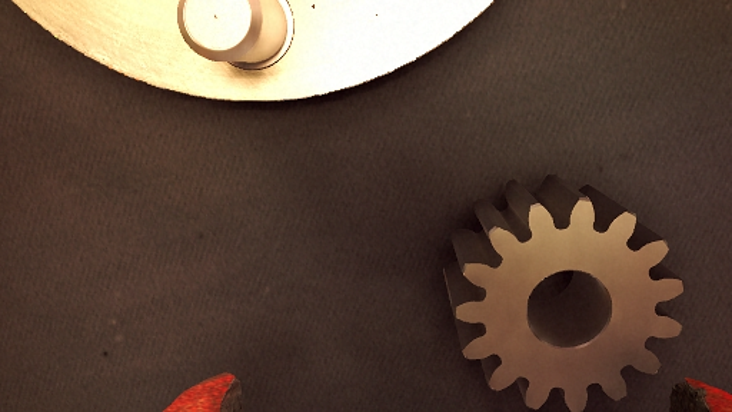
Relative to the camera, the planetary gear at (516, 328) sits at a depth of 4.8 inches.
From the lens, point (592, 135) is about 5.4 inches away.
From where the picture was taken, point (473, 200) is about 5.6 inches away.
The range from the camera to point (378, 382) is 6.0 inches.
